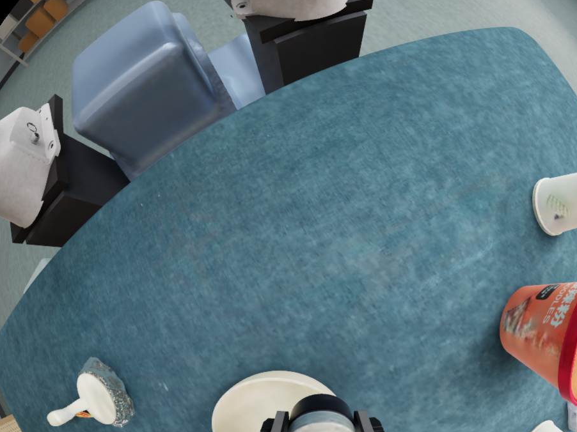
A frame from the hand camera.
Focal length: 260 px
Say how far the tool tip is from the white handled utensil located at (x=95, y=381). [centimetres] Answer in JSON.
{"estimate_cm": 27.5}
